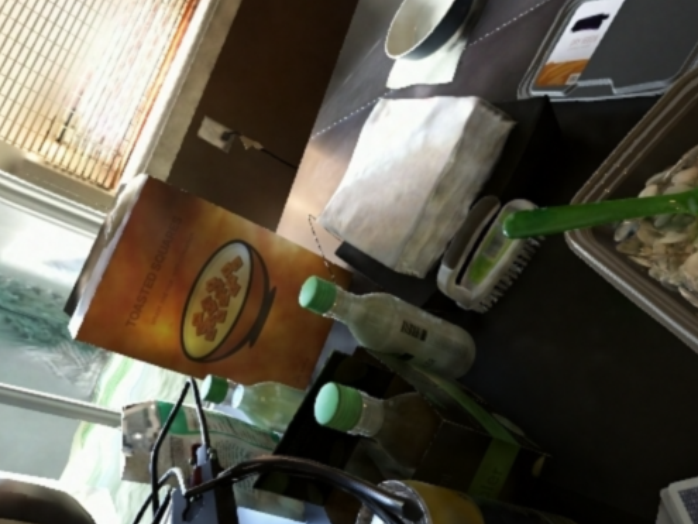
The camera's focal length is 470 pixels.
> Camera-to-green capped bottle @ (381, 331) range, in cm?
Approx. 36.5 cm
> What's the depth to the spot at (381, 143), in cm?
Approx. 51.4 cm
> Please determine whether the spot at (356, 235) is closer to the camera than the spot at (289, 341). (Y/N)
Y
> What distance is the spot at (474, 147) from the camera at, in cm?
Approx. 43.0 cm
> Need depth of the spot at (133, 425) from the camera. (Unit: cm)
Approx. 48.4 cm
